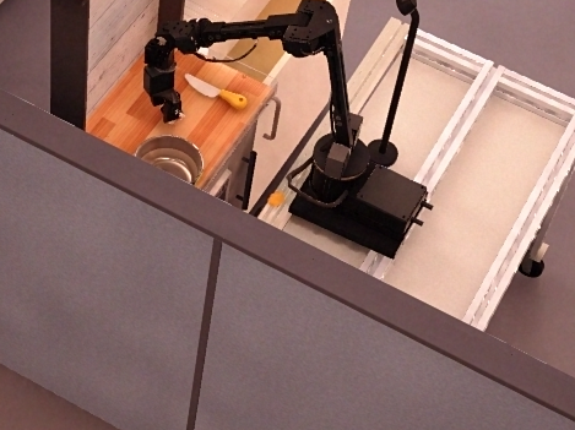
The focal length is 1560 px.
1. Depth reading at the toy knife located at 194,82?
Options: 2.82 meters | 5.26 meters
2.82 meters
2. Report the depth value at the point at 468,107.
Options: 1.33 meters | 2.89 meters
2.89 meters
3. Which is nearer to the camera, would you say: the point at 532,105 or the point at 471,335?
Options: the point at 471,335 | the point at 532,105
the point at 471,335
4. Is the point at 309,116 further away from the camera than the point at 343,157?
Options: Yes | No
Yes
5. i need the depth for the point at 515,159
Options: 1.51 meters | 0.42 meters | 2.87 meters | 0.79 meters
2.87 meters
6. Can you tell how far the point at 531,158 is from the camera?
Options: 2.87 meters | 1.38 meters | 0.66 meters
2.87 meters
